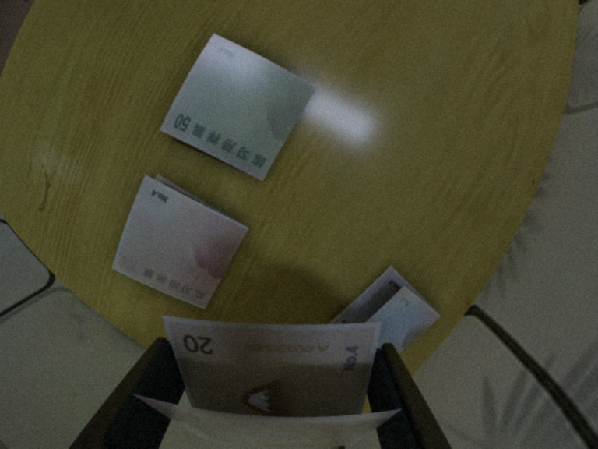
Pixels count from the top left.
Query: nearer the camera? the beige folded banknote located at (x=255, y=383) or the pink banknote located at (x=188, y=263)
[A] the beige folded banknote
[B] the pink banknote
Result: A
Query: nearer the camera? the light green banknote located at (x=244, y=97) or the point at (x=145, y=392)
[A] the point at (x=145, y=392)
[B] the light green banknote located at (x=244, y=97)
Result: A
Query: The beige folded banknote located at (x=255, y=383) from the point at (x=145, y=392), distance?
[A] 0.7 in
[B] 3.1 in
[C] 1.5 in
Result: C
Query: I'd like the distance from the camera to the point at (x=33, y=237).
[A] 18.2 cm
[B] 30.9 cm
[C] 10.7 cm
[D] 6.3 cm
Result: A
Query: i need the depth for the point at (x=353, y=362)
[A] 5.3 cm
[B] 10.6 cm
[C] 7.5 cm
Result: C
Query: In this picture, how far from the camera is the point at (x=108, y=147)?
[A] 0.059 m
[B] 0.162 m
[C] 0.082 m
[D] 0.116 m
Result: B
